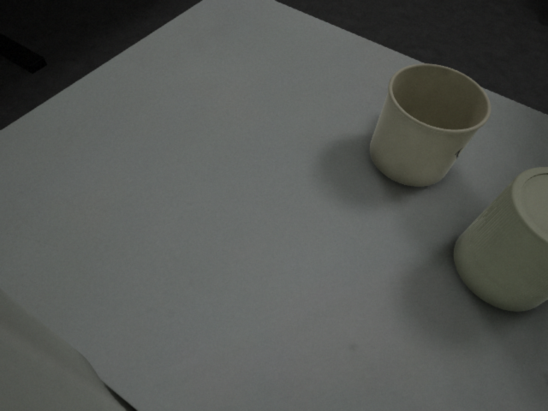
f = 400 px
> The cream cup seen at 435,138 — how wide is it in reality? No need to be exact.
approximately 12 centimeters
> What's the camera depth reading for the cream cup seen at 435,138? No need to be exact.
approximately 36 centimeters
